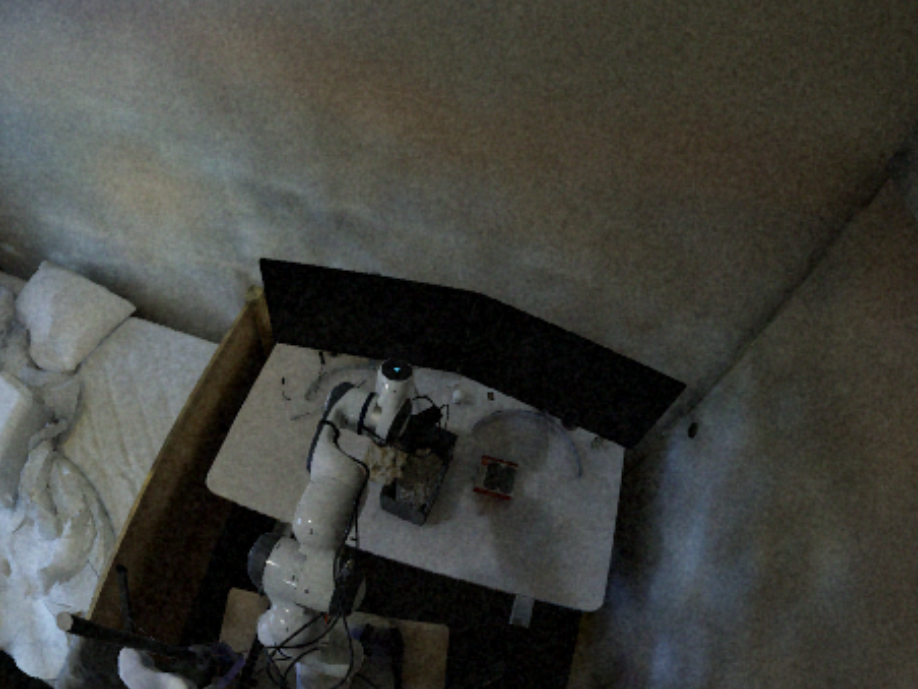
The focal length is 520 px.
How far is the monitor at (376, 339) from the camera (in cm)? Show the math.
True size ≈ 60.6 cm
Edges: (272, 326), (462, 351)
Size in the image = √((462 - 272)² + (351 - 326)²) = 192 px
Depth = focal length · true size / size in the image = 520 · 60.6 / 192 = 164.1 cm
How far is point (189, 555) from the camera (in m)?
1.64
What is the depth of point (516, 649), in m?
2.11
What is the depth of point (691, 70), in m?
0.88
